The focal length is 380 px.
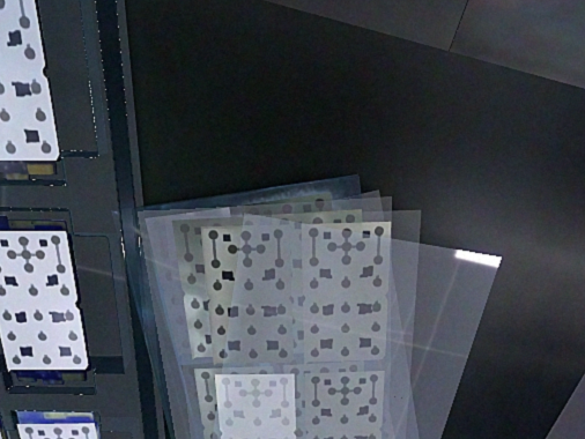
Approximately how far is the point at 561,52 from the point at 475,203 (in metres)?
0.892

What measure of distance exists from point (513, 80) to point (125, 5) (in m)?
0.183

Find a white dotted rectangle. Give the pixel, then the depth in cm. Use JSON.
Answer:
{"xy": [10, 97], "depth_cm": 17.2}

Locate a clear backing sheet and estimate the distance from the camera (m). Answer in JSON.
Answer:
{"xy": [287, 431], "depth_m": 0.200}

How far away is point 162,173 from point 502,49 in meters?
0.908

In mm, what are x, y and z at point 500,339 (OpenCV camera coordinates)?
(118, 68, 208)

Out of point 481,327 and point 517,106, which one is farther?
point 481,327

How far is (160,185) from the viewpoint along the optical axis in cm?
19.3

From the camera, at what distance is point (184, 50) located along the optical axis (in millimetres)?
182

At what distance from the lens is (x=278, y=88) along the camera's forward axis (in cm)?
18.5

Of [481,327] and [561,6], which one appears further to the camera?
[561,6]

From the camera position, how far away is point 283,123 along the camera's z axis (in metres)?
0.187

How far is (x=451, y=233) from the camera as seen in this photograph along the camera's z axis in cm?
19.7

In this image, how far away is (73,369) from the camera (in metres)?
0.196

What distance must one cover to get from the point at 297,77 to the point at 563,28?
94.0 centimetres

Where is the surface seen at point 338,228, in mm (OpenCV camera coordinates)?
(22, 5, 184)

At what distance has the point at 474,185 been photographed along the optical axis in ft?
0.632

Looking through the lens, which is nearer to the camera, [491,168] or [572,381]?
[491,168]

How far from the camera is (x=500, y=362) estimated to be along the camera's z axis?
211 mm
